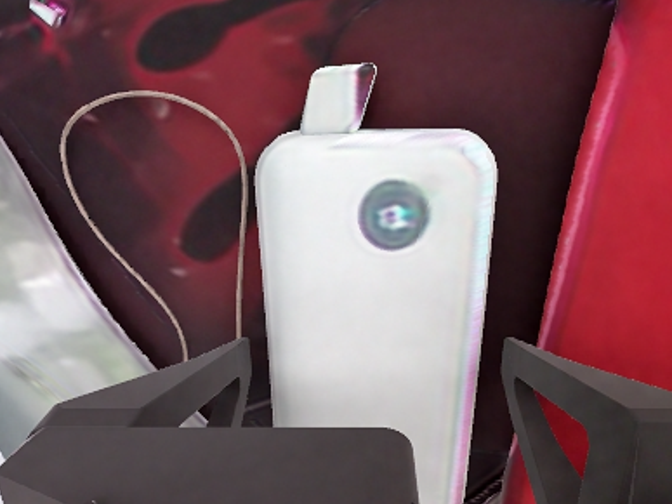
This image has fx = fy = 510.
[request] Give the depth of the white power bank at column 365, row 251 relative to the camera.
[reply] Approximately 15.0 cm
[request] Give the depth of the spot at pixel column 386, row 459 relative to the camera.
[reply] Approximately 8.5 cm
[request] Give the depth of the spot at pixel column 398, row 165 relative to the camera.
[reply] Approximately 13.9 cm
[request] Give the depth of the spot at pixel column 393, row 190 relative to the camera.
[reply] Approximately 14.2 cm
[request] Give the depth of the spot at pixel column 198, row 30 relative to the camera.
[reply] Approximately 15.3 cm
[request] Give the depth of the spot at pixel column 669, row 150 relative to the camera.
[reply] Approximately 12.6 cm
